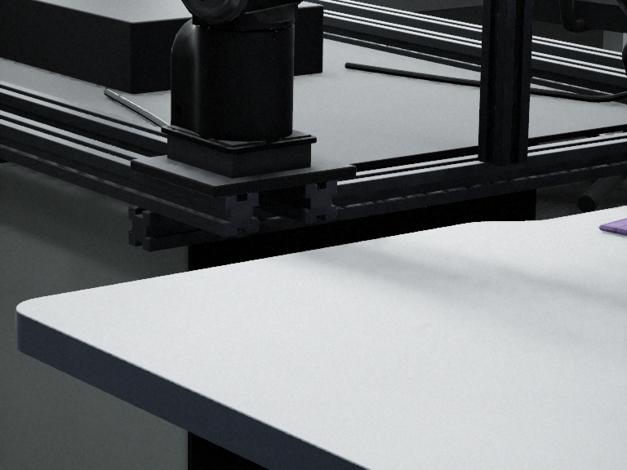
quick q: point (580,324) farther from cam than point (95,65)? (Y/N)

N.

Tell me how far into the scene point (444,380) sits, measured from the camera.

1.25 metres.

Which is nearest the camera out of point (171,193) and point (463,303)?

Point (463,303).

From the camera, how far is point (90,368)?

1.32 metres.

Give the depth of point (619,419) relative to the camera.

1.19 metres.

